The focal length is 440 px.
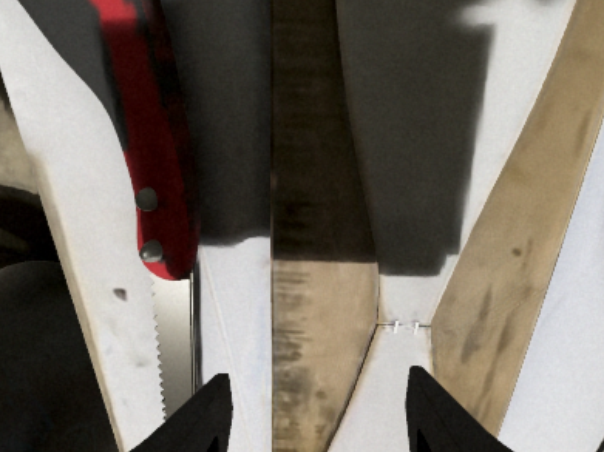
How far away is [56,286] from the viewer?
514 mm

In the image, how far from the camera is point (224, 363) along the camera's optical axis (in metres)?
0.196

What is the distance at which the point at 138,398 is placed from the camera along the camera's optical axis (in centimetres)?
20.8

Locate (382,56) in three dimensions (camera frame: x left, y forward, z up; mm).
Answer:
(-23, 126, 47)

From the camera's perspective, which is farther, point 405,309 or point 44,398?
point 44,398

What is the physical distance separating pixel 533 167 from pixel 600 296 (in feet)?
0.232

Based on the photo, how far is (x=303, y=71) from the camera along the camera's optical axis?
0.439 ft

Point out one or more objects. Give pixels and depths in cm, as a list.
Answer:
- hand saw [124,16]: 12.6 cm
- wooden plank [340,256]: 15.7 cm

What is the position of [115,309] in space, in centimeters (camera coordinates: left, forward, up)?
(7.8, 18.8, -3.5)

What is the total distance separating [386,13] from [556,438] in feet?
0.664

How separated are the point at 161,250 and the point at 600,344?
179 mm

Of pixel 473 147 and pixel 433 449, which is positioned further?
pixel 473 147

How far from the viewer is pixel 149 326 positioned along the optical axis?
0.625ft

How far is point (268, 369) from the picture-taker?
0.195 meters

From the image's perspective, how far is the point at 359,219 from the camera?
0.151 metres

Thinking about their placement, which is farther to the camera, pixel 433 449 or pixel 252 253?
pixel 252 253

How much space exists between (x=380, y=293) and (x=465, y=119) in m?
0.065

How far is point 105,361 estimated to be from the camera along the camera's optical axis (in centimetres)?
20.0
